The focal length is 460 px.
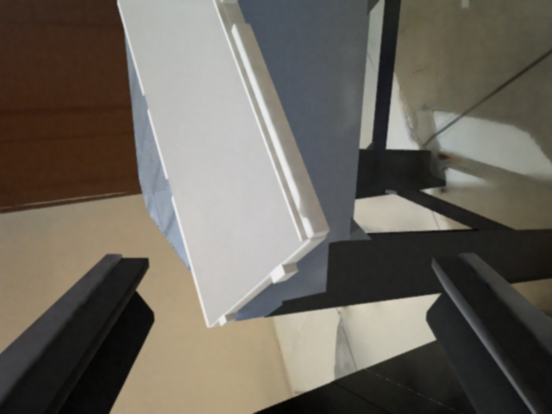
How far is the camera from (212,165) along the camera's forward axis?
0.810 ft

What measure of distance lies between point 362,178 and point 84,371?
1.943 feet

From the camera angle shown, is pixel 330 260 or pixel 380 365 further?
pixel 380 365

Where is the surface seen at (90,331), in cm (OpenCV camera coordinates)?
(-3.7, 2.5, 9.3)

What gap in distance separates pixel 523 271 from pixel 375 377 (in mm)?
191

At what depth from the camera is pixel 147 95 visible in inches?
13.99

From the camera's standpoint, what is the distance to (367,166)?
2.192ft

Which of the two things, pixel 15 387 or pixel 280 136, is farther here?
pixel 280 136

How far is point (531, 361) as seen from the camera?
0.08m

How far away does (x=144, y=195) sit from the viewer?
0.48 m

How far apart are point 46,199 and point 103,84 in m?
0.54

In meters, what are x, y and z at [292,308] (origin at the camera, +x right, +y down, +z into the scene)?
(0.011, 0.068, 0.306)

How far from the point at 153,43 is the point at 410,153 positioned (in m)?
0.49

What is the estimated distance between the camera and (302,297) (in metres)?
0.29

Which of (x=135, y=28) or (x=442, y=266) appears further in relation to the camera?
(x=135, y=28)

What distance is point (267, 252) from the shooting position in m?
0.20

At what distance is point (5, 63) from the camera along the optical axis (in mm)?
733
